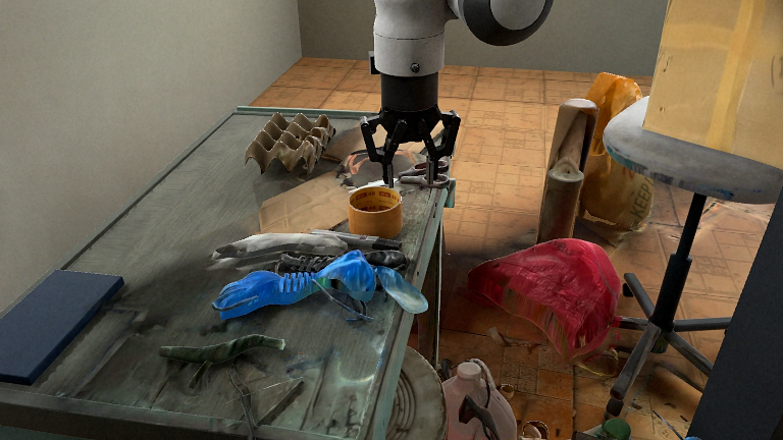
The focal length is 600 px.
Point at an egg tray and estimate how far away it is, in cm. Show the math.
Pixel: (297, 135)
Edge pixels: (252, 141), (326, 146)
Size in pixels = √((326 − 252)² + (146 − 141)²) = 74 px
Real size ≈ 12.9 cm
Distance from the camera = focal length × real size / size in pixels = 600 × 12.9 / 74 = 104.6 cm
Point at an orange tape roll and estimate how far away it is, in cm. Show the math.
Pixel: (362, 204)
Edge pixels: (347, 212), (401, 212)
Size in pixels = 401 − 347 = 54 px
Real size ≈ 7.6 cm
Distance from the camera = focal length × real size / size in pixels = 600 × 7.6 / 54 = 84.4 cm
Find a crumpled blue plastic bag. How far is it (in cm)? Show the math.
Pixel: (352, 267)
Edge pixels: (230, 283), (413, 286)
Size in pixels = √((413 − 230)² + (286 − 283)²) = 183 px
Real size ≈ 22.7 cm
Distance from the camera = focal length × real size / size in pixels = 600 × 22.7 / 183 = 74.4 cm
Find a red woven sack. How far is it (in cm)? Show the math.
Pixel: (573, 309)
Edge pixels: (514, 252), (611, 325)
Size in pixels = √((611 − 514)² + (325 − 252)²) = 121 px
Real size ≈ 32.2 cm
Distance from the camera = focal length × real size / size in pixels = 600 × 32.2 / 121 = 159.7 cm
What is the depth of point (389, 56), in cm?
73.3
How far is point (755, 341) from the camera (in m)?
0.90
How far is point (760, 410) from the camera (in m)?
0.90
